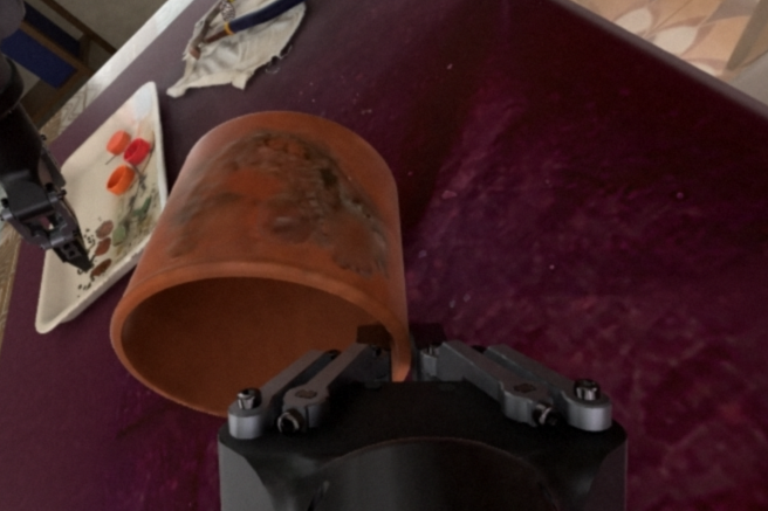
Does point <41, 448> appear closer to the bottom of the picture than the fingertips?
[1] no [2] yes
[2]
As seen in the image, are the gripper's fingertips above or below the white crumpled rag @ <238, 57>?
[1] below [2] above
[1]
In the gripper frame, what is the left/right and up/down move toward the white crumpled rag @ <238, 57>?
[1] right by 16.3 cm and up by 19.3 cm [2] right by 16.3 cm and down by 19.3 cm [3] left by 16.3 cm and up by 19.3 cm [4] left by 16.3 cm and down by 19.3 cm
[3]
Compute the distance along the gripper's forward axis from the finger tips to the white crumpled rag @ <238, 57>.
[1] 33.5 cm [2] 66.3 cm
[1]
